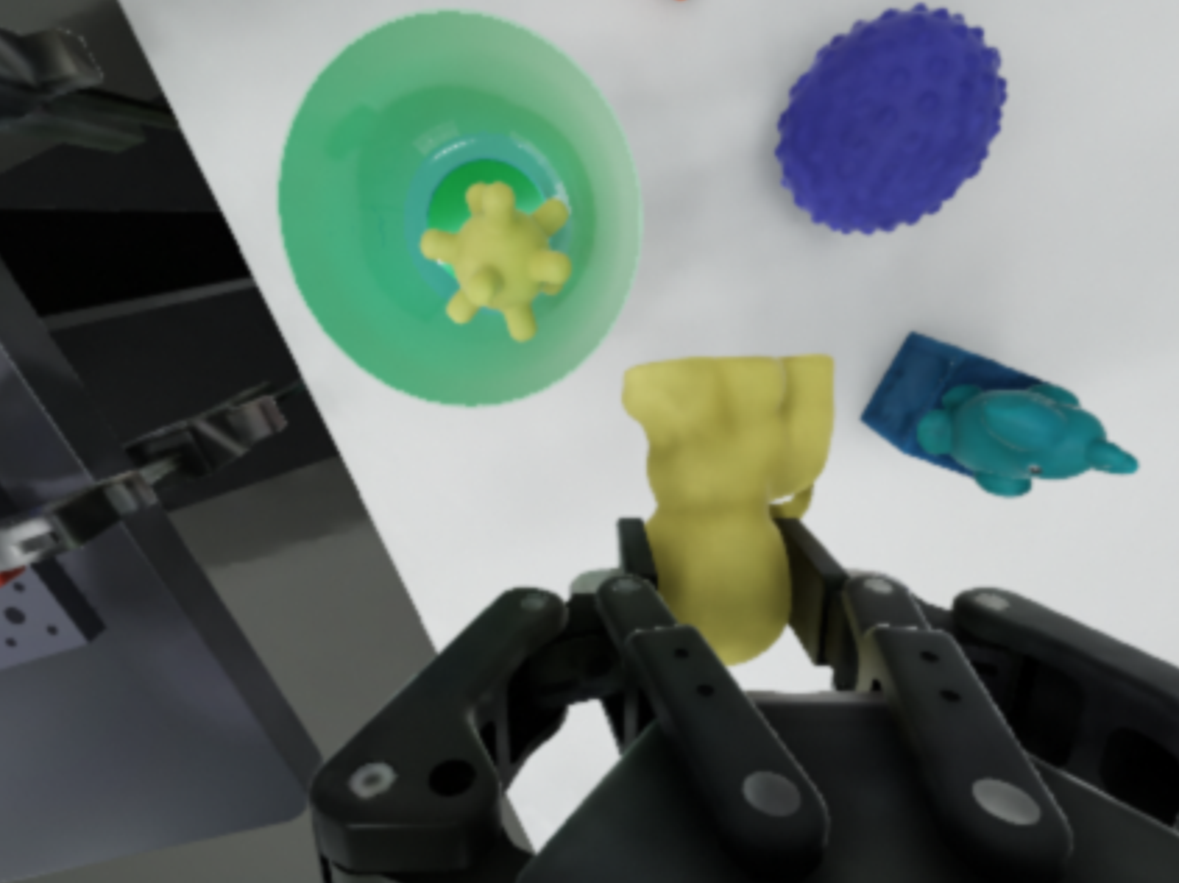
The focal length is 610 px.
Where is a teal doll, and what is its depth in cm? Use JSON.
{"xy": [1021, 430], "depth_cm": 23.7}
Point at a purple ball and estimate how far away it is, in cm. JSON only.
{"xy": [862, 154], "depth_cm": 23.8}
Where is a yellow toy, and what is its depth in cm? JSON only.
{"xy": [742, 408], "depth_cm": 15.7}
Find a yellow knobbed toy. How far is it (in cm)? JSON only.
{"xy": [491, 246], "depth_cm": 27.4}
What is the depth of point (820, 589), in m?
0.13
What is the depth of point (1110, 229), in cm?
30.9
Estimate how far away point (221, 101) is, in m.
0.31
